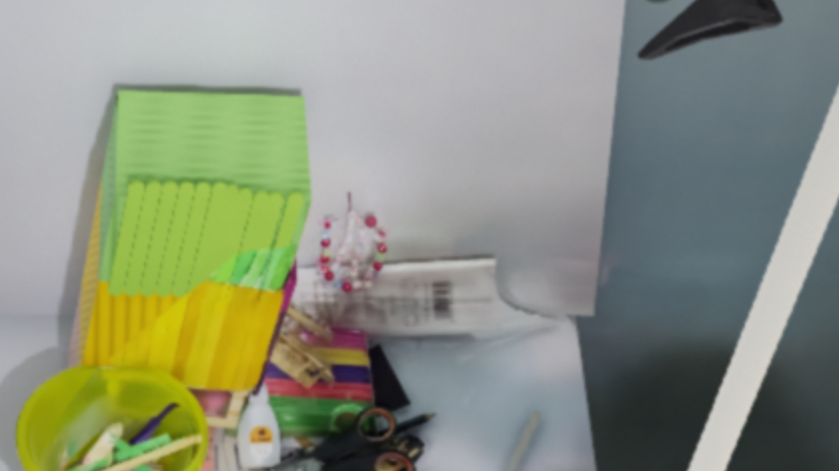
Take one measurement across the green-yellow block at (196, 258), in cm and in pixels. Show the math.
Real size ≈ 15.0 cm
Edges: (90, 238), (296, 277)
Apparent size = √((296 − 90)² + (277 − 238)²) = 210 px
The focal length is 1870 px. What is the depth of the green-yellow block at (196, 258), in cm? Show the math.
Depth = focal length × real size ÷ apparent size = 1870 × 15.0 ÷ 210 = 133.6 cm
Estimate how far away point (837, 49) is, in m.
1.305
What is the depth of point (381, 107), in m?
1.312
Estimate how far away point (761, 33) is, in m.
1.289
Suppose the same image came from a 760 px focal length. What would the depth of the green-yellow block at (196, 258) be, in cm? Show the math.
Depth = focal length × real size ÷ apparent size = 760 × 15.0 ÷ 210 = 54.3 cm
